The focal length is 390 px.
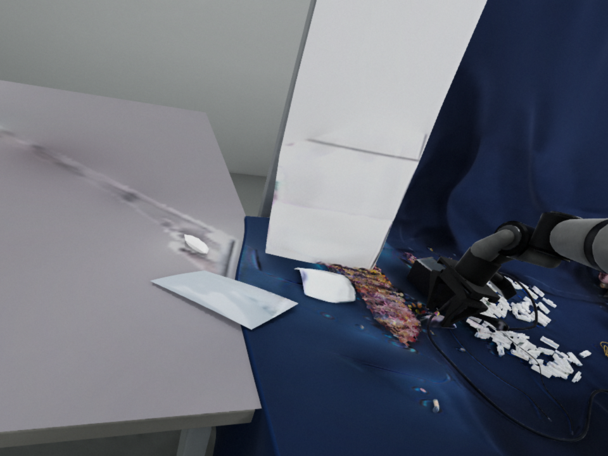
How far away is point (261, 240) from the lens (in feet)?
2.76

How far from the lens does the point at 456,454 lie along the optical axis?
20.89 inches

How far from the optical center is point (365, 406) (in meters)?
0.55

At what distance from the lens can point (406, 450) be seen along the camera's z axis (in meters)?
0.51

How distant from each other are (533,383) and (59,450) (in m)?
1.17

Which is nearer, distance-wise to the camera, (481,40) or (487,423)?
(487,423)

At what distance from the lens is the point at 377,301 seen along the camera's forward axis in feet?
2.48

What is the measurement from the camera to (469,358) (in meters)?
0.70

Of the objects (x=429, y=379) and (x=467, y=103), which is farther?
(x=467, y=103)

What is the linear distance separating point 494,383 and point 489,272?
7.05 inches

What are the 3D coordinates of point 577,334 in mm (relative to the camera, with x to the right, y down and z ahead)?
(563, 222, 874)

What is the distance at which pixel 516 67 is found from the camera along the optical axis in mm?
840

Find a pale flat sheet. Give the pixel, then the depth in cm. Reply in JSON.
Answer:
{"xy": [266, 304], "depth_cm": 65.1}

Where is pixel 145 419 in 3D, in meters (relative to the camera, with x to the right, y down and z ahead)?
(-0.190, 0.229, 0.448)

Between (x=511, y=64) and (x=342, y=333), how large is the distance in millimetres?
639

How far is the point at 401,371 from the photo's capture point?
630mm

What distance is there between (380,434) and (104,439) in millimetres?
949

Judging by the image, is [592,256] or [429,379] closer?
[592,256]
